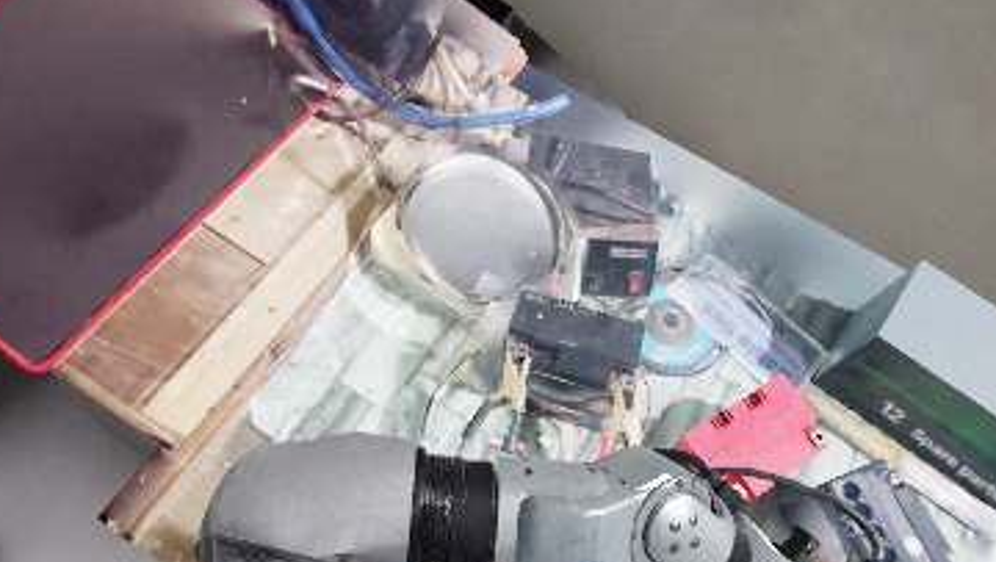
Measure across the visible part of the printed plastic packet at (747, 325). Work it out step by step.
True size ≈ 16.0 cm
Edge pixels: (683, 269), (810, 379)
Size in the image = √((810 - 683)² + (379 - 269)²) = 168 px
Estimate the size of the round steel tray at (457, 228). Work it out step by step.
True size ≈ 16.2 cm
Edge pixels: (395, 228), (564, 228)
Size in the image = 564 - 395 = 169 px
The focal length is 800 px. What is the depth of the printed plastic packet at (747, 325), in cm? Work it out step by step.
Distance from the camera = focal length × true size / size in the image = 800 × 16.0 / 168 = 76.2 cm
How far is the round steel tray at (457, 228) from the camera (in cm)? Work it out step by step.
Distance from the camera = focal length × true size / size in the image = 800 × 16.2 / 169 = 76.7 cm
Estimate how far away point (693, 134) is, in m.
1.740
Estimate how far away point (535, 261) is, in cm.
75.9
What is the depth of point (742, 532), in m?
0.442
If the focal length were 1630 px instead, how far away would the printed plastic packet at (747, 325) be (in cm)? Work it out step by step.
Distance from the camera = focal length × true size / size in the image = 1630 × 16.0 / 168 = 155.2 cm
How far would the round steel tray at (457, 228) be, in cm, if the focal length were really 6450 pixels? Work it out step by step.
Distance from the camera = focal length × true size / size in the image = 6450 × 16.2 / 169 = 618.3 cm
